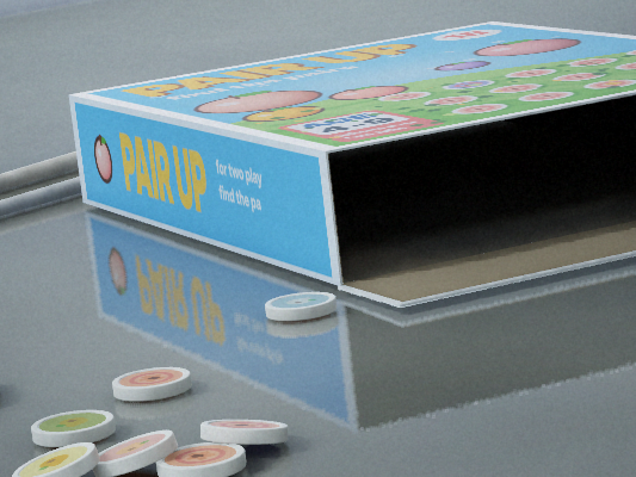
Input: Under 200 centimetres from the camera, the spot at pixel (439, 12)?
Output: Yep.
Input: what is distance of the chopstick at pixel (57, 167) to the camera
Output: 85.4 centimetres.
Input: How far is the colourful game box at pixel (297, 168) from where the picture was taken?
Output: 63.8 centimetres.
